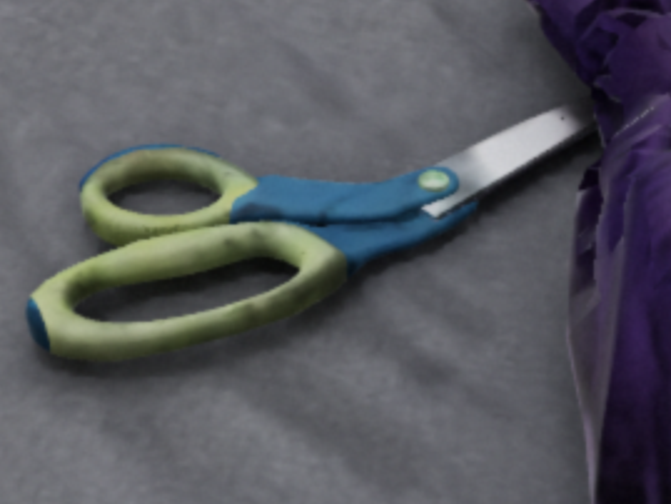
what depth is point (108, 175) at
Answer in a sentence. It's roughly 0.484 metres from the lens.
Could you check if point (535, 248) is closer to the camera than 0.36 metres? No
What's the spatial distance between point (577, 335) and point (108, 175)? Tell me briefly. Looks like 0.148 metres.
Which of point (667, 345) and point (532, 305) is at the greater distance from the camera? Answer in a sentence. The farther one is point (532, 305).
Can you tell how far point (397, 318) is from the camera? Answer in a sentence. That's 0.447 metres.
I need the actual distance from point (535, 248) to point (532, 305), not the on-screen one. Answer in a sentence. The distance is about 0.023 metres.
